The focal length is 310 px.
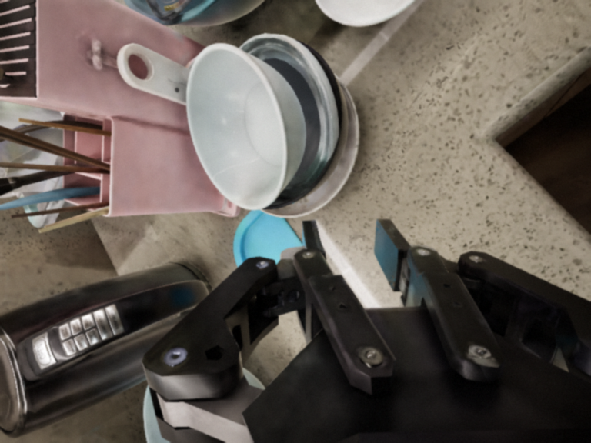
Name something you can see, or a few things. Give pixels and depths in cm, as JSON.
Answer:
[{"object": "white utensil", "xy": [171, 88], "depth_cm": 32.1}, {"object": "pale bowl", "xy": [255, 125], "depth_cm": 34.7}, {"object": "chopstick", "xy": [61, 168], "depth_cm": 29.7}, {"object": "blue utensil", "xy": [71, 194], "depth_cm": 35.6}]

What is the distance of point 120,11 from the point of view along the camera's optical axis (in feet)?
0.92

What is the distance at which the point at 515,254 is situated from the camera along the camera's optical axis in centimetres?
28.7

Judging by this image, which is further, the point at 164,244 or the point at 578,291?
the point at 164,244

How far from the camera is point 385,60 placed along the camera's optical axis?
330mm

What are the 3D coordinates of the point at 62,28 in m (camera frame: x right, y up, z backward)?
(-0.183, 0.153, -0.247)

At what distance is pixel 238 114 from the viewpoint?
35.2cm

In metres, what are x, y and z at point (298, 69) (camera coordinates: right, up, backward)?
(0.003, 0.136, -0.281)

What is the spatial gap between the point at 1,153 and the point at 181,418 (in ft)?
1.83

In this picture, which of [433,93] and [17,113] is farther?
[17,113]

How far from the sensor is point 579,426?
0.06 meters

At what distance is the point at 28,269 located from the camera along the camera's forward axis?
51.9 centimetres

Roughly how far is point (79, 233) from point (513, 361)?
28.46 inches

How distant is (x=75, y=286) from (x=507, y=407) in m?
0.66

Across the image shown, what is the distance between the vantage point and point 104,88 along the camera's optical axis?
28.3cm

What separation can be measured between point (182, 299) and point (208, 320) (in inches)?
11.78

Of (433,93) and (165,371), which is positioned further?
(433,93)

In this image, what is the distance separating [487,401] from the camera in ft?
0.22
